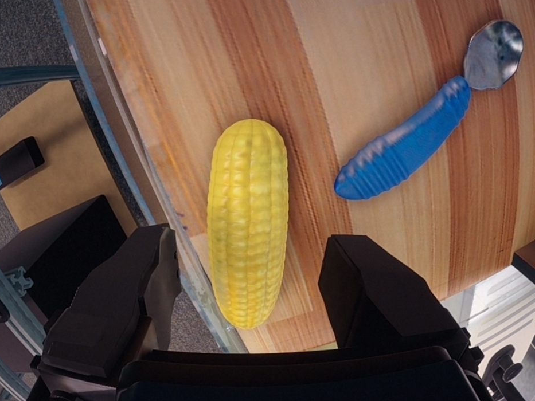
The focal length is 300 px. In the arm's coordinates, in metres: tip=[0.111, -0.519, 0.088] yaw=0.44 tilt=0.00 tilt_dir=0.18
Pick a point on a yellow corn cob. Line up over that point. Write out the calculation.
Yellow corn cob: at (244, 252)
Going straight down, the gripper lands at: (253, 239)
Error right in the image ≈ -0.003 m
Error up in the image ≈ -0.005 m
Image right, in the arm's axes = (cos(yaw), sin(yaw)) = (cos(0.44), sin(0.44)) = (0.905, 0.426)
Image up, in the arm's axes = (-sin(yaw), cos(yaw)) = (-0.426, 0.905)
Move = error right × image right + error up × image up = -0.003 × (0.905, 0.426) + (-0.005) × (-0.426, 0.905) = (-0.001, -0.006) m
Goal = tip + move = (0.111, -0.519) + (-0.001, -0.006) = (0.110, -0.525) m
Distance to move = √((-0.001)² + (-0.006)²) = 0.006 m
Lined up before moving (within 0.02 m)? 0.006 < 0.02, so yes
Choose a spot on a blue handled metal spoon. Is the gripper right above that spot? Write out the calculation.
Blue handled metal spoon: at (385, 172)
Going straight down, the gripper lands at: (253, 239)
Error right in the image ≈ 0.054 m
Error up in the image ≈ 0.020 m
Image right, in the arm's axes = (cos(yaw), sin(yaw)) = (cos(0.44), sin(0.44)) = (0.905, 0.426)
Image up, in the arm's axes = (-sin(yaw), cos(yaw)) = (-0.426, 0.905)
Move = error right × image right + error up × image up = 0.054 × (0.905, 0.426) + 0.020 × (-0.426, 0.905) = (0.040, 0.041) m
Goal = tip + move = (0.111, -0.519) + (0.040, 0.041) = (0.151, -0.478) m
Distance to move = √(0.040² + 0.041²) = 0.057 m
Lined up (within 0.02 m)? 0.057 ≥ 0.02, so no
